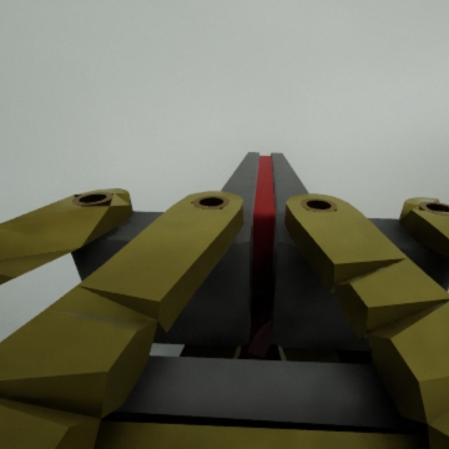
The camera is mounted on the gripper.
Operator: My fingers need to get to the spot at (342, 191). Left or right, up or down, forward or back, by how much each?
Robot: 0.042 meters right, then 0.015 meters down, then 0.033 meters forward
